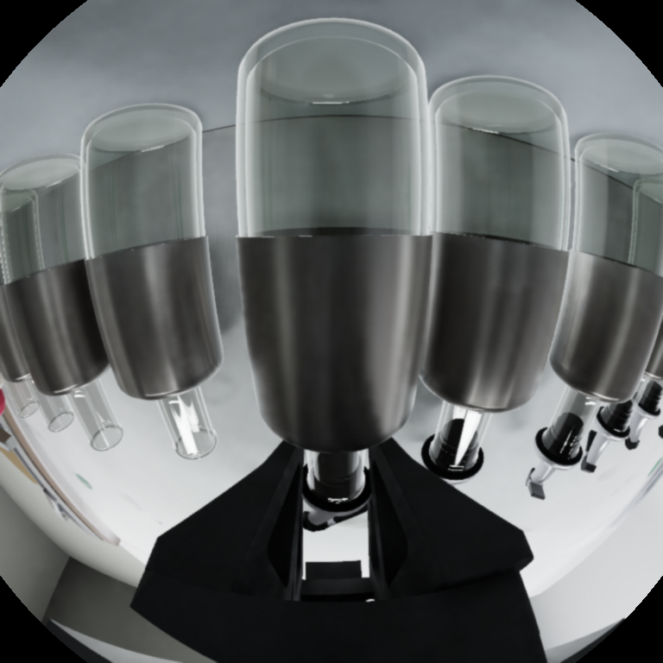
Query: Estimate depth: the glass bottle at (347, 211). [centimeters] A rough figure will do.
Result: Looks like 5 cm.
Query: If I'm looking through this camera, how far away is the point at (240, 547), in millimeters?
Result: Its depth is about 40 mm.
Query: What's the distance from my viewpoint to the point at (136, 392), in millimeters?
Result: About 89 mm from the camera.
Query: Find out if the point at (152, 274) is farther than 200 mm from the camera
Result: no
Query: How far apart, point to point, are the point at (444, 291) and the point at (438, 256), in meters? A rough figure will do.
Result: Looks like 0.01 m.
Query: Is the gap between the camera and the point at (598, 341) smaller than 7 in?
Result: yes
